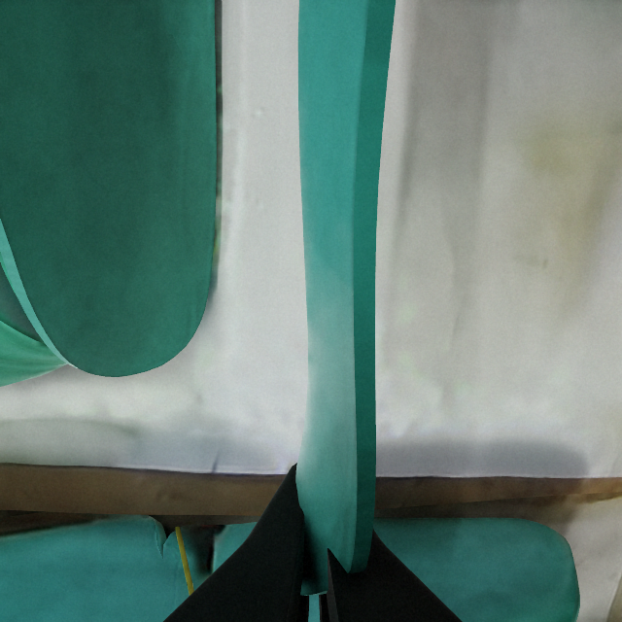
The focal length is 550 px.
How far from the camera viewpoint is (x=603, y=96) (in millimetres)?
139

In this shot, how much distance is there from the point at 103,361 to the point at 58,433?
1.99 inches

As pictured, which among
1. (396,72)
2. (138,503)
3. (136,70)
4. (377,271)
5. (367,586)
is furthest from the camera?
(138,503)

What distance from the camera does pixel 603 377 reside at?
173 millimetres

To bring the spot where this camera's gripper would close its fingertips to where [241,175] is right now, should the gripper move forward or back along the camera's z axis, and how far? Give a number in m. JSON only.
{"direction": "forward", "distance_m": 0.026}

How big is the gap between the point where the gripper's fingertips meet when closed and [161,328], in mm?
57

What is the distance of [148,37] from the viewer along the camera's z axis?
0.112m

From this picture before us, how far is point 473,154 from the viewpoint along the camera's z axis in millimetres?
142

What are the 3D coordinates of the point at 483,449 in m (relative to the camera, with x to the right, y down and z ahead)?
(0.057, 0.046, 0.181)

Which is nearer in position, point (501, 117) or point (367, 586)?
point (367, 586)

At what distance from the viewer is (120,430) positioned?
0.162 m

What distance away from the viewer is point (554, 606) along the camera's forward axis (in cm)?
16.3

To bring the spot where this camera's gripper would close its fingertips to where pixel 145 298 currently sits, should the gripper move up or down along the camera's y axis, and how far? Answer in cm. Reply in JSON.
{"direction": "up", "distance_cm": 3.9}

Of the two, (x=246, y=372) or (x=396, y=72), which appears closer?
(x=396, y=72)

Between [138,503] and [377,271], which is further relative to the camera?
[138,503]

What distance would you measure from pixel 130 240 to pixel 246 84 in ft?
0.152

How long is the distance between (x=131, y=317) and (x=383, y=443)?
92 mm

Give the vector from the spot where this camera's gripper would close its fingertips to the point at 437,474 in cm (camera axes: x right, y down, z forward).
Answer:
(4.2, 1.9, 7.2)

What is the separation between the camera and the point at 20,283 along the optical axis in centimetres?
9.0

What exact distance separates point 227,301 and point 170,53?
2.49 inches

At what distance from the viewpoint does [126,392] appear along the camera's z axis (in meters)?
0.151

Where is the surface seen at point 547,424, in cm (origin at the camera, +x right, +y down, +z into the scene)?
(7.8, 3.7, 18.0)

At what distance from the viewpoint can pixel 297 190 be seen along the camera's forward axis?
141mm

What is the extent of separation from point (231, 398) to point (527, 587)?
0.354 feet

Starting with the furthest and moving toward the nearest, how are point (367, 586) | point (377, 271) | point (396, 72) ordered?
point (377, 271) → point (396, 72) → point (367, 586)

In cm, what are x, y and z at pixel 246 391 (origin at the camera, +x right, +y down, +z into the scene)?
(-1.9, 2.4, 16.3)
